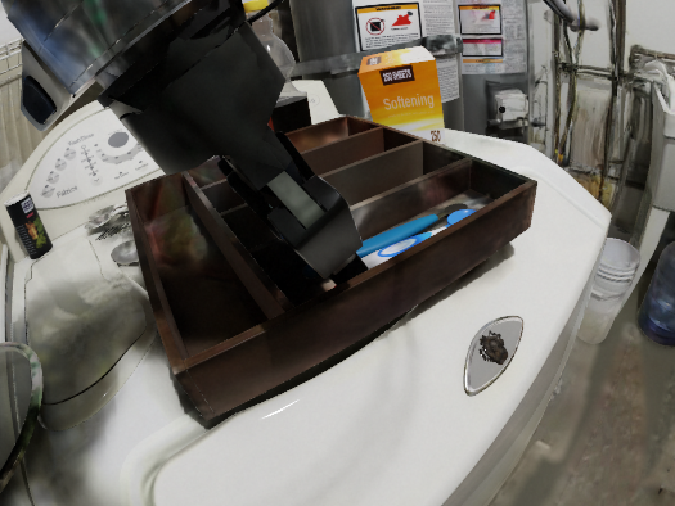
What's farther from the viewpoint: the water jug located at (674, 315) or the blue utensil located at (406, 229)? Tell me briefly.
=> The water jug is further away.
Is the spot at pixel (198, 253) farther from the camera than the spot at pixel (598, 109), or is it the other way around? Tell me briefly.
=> The spot at pixel (598, 109) lies farther out.
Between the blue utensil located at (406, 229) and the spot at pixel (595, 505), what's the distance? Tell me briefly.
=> Somewhere around 1.075 m.
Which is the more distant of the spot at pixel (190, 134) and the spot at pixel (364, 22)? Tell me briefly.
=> The farther one is the spot at pixel (364, 22).
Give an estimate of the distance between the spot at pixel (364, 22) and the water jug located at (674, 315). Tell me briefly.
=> Close to 1.424 m.
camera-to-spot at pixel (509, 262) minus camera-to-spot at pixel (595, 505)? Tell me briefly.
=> -0.380 m.
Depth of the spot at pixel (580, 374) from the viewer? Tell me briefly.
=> Roughly 1.097 m from the viewpoint.
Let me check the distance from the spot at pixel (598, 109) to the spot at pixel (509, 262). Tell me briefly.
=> Best guess: 1.576 m.
